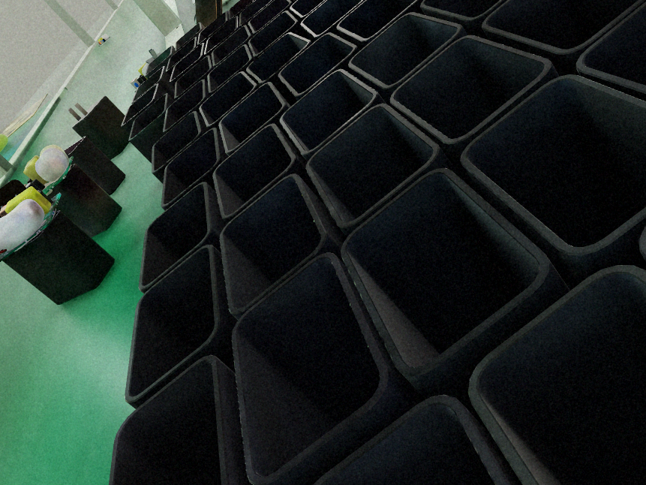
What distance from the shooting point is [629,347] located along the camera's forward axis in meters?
0.101

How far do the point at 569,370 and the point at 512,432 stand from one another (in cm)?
1.3

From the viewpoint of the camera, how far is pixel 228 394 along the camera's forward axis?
0.141 m

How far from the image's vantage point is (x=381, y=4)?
292 mm

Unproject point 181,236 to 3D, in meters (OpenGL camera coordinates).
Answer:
(-0.054, 0.002, -0.259)

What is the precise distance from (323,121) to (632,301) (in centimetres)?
17.1

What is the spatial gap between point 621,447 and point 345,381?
0.073 meters

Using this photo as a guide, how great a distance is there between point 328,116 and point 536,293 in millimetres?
163

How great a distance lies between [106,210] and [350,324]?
0.445 metres

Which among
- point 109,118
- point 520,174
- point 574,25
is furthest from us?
point 109,118

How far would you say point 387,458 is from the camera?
0.334ft

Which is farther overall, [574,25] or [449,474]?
[574,25]

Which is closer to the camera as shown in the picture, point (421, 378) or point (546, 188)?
point (421, 378)

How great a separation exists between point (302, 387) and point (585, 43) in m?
0.103

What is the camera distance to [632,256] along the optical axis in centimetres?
10.0

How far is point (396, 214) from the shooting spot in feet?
0.490

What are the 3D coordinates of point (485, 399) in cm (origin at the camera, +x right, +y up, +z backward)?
(2.3, -2.2, -9.5)

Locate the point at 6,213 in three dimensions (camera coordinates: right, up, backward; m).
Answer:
(-0.221, 0.020, -0.475)

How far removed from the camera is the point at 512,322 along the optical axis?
103 mm

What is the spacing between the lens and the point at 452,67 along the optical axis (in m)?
0.194

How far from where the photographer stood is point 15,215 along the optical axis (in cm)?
43.6

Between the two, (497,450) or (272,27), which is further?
(272,27)

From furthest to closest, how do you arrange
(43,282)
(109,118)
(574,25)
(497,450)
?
(109,118), (43,282), (574,25), (497,450)
